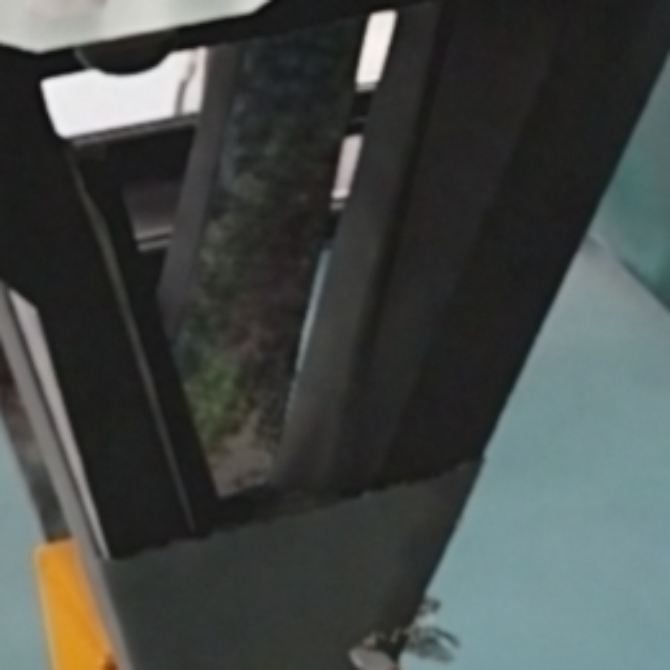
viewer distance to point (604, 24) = 0.168 m.
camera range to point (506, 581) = 0.671 m.
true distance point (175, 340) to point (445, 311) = 0.051 m.
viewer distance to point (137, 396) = 0.173 m.
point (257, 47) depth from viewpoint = 0.221 m.
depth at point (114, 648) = 0.195 m.
